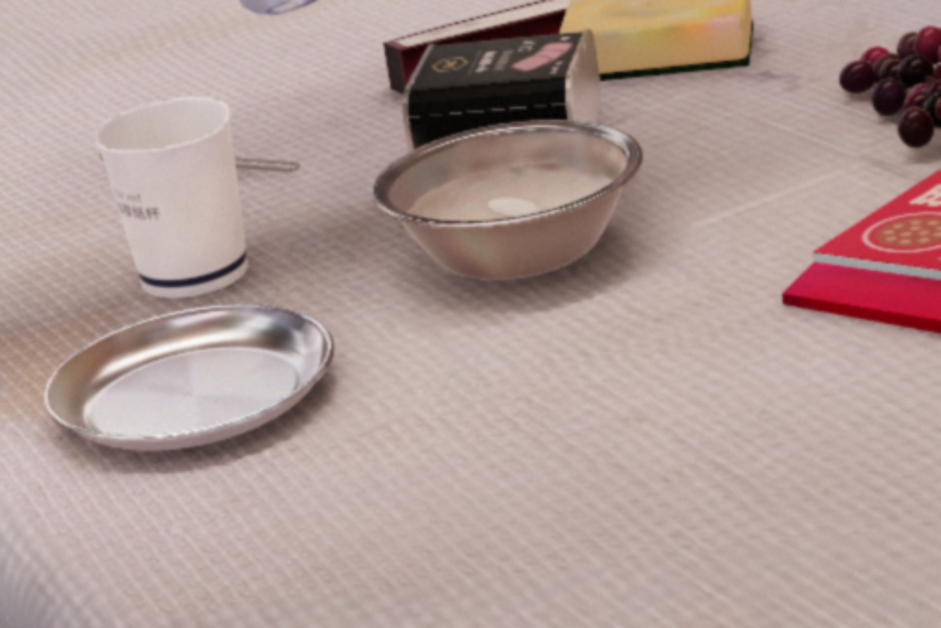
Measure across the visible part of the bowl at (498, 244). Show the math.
Real size ≈ 11.2 cm
Edge pixels: (390, 215), (622, 186)
Apparent size = √((622 - 390)² + (215 - 186)²) = 234 px
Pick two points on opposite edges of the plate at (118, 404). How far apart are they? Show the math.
Real size ≈ 13.7 cm
Edge pixels: (47, 413), (333, 342)
Apparent size = √((333 - 47)² + (413 - 342)²) = 295 px
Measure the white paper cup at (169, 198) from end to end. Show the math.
Real size ≈ 10.7 cm
Edge pixels: (160, 101), (180, 296)
Apparent size = √((180 - 160)² + (296 - 101)²) = 196 px
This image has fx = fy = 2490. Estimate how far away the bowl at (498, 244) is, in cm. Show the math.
Depth = focal length · real size / apparent size = 2490 · 11.2 / 234 = 119.2 cm
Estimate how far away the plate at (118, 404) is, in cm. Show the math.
Depth = focal length · real size / apparent size = 2490 · 13.7 / 295 = 115.6 cm
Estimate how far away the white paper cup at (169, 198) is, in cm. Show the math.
Depth = focal length · real size / apparent size = 2490 · 10.7 / 196 = 135.9 cm
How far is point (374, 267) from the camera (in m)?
1.278
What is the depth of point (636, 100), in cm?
142.8
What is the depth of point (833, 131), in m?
1.329
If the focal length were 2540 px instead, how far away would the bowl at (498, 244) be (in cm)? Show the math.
Depth = focal length · real size / apparent size = 2540 · 11.2 / 234 = 121.6 cm
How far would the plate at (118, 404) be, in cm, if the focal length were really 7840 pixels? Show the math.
Depth = focal length · real size / apparent size = 7840 · 13.7 / 295 = 364.1 cm
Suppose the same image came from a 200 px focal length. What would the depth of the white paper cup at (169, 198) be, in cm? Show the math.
Depth = focal length · real size / apparent size = 200 · 10.7 / 196 = 10.9 cm
